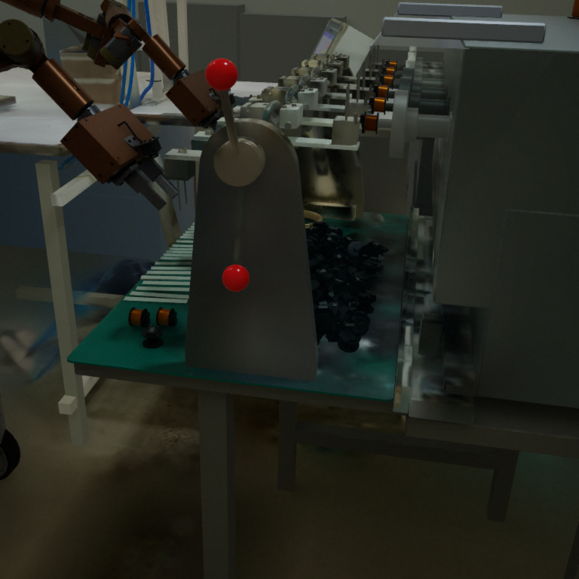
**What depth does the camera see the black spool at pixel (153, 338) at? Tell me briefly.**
About 944 mm.

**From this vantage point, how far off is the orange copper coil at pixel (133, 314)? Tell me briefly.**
995 mm.

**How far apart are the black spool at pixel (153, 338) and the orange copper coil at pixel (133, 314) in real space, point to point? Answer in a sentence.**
They're about 71 mm apart.

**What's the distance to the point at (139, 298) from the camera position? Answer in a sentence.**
I'd say 1088 mm.

